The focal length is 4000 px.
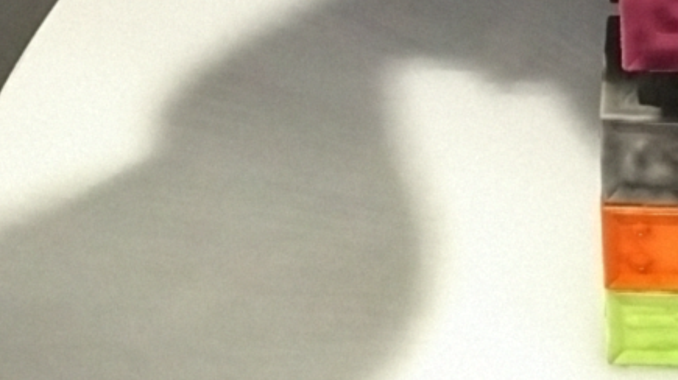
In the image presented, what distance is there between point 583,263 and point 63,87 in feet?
0.843

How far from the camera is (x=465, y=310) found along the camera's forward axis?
1.710 m

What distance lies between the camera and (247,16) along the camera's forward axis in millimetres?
1826

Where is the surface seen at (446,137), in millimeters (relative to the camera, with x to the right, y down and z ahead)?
(48, -23, 1772)

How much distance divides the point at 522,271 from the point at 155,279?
0.159 metres

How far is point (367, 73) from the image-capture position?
179.9 centimetres

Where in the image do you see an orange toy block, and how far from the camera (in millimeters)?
(644, 257), 1629 millimeters

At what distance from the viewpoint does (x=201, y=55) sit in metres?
1.812

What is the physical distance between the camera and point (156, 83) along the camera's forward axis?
1804 millimetres

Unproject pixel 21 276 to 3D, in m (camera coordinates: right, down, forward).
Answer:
(-0.138, 0.038, 1.738)

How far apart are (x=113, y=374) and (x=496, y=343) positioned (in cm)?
16.3

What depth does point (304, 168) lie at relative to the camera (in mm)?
1766

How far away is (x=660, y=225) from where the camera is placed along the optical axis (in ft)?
5.290

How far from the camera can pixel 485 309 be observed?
1709 millimetres

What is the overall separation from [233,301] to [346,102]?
0.121m
